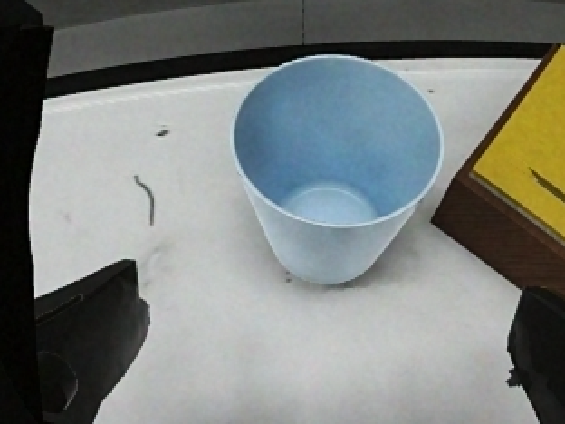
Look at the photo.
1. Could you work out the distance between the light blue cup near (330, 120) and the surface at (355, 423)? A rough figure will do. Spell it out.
thirteen centimetres
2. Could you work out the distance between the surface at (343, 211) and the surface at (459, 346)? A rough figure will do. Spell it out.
nine centimetres
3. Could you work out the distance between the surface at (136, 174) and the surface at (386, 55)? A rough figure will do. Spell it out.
eighteen centimetres
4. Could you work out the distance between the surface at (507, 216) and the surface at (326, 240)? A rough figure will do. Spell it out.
nine centimetres
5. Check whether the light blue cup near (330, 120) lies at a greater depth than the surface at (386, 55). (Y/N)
N
